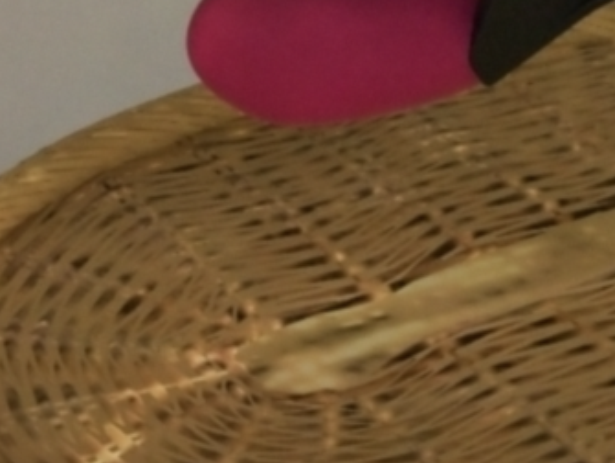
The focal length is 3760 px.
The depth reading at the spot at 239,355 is seventy-eight centimetres.
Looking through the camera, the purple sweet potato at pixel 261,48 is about seventy-nine centimetres away.
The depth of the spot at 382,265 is eighty-one centimetres.
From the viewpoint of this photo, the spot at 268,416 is seventy-six centimetres away.
